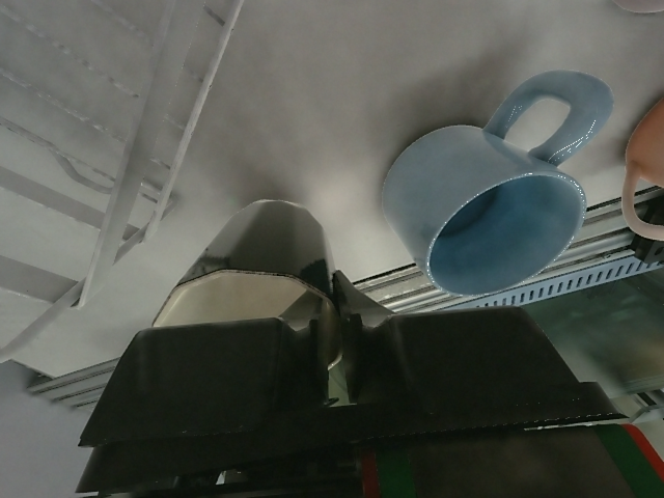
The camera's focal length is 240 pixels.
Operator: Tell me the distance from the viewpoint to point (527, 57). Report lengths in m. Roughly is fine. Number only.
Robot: 0.16
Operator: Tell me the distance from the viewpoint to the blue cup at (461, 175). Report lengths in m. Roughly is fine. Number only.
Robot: 0.13
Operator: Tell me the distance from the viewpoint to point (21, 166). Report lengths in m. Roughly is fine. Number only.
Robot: 0.18
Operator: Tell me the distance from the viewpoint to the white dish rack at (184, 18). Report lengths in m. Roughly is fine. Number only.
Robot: 0.06
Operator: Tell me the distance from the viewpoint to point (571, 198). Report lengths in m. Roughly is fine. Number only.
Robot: 0.13
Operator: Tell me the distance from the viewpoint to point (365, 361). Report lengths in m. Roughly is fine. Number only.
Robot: 0.06
